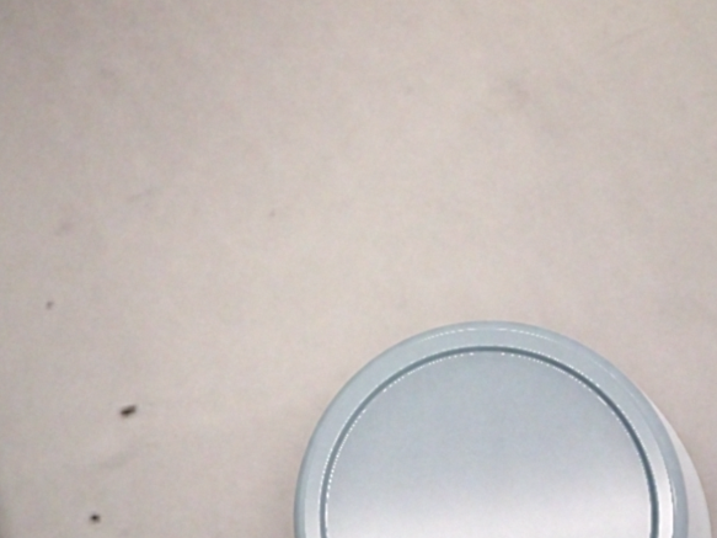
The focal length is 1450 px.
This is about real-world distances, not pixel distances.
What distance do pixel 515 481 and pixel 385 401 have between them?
22 millimetres

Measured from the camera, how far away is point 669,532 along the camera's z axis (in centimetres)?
19.8

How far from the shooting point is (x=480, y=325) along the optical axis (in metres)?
0.209

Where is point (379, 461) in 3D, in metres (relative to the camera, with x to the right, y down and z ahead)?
(0.003, 0.027, 0.208)

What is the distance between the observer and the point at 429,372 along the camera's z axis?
0.689 ft

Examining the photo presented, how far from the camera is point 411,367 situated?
0.689 feet

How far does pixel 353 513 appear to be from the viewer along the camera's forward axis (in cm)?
20.7

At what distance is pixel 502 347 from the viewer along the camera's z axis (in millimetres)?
208

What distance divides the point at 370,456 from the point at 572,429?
29 mm

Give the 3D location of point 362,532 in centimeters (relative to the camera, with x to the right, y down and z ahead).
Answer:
(0.1, 3.7, 20.6)

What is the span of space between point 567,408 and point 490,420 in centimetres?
1.1

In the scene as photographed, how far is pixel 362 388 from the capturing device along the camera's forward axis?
21.0 cm

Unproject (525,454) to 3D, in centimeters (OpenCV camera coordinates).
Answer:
(2.4, 2.6, 20.5)

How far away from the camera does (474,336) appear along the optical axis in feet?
0.685

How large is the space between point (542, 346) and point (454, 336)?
0.042ft

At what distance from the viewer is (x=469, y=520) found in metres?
0.204
